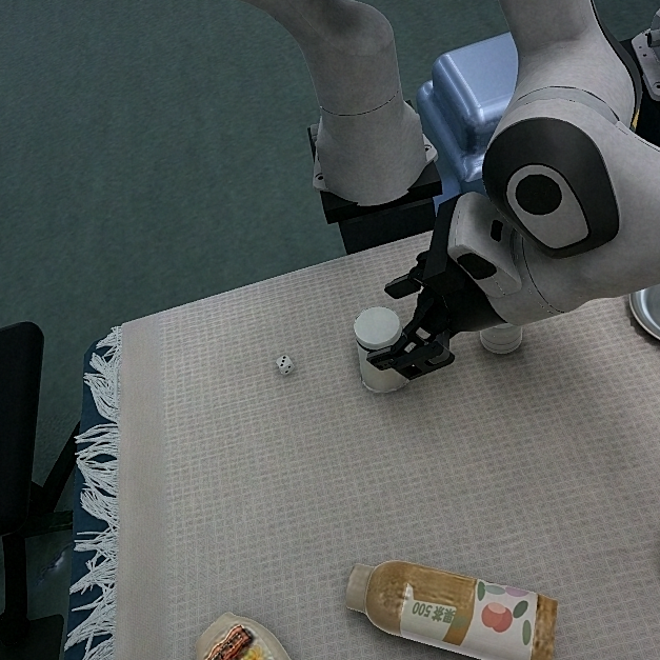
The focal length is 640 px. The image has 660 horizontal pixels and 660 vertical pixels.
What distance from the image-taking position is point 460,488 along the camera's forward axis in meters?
0.66

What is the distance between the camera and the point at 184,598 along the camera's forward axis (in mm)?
653

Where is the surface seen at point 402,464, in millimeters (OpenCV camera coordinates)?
(78, 145, 687)

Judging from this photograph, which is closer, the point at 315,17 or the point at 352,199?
the point at 315,17

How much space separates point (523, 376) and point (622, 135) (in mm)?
331

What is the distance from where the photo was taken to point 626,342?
28.10 inches

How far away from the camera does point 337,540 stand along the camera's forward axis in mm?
654

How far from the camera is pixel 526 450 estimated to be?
2.187 feet

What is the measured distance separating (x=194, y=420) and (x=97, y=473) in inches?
5.03

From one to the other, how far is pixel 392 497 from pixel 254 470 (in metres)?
0.16

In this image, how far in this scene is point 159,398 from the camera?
0.81m

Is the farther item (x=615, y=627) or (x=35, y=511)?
(x=35, y=511)

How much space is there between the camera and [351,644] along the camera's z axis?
0.59 meters

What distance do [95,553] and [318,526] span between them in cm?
25.3

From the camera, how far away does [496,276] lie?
0.53 m

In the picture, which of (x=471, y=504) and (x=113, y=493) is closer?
(x=471, y=504)

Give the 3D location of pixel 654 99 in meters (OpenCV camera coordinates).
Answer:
(0.460, -0.327, 0.906)
